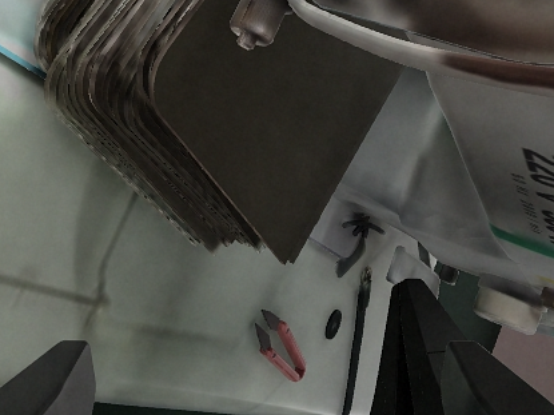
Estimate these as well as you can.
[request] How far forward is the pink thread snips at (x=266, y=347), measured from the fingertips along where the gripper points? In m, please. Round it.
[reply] The pink thread snips at (x=266, y=347): 0.31 m.
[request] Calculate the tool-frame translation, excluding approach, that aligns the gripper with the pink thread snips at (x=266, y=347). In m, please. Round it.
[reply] Shift 0.01 m to the left and 0.30 m down.
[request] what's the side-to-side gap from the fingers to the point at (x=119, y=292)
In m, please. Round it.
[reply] It's 0.08 m to the left.
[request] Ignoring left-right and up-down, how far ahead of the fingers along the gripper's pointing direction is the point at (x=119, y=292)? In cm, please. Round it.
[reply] 22 cm.
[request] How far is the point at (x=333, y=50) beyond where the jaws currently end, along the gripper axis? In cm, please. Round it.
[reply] It's 21 cm.
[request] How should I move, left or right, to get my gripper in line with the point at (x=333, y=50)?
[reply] Pretty sure it's right.
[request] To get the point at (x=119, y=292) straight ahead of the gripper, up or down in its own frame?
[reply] In the gripper's frame, the vertical direction toward the point at (x=119, y=292) is down.
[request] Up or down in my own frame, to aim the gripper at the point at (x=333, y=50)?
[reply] In the gripper's frame, the vertical direction toward the point at (x=333, y=50) is down.
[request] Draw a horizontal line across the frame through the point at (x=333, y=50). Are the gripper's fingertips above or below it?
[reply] In the frame, the gripper's fingertips are below the point at (x=333, y=50).
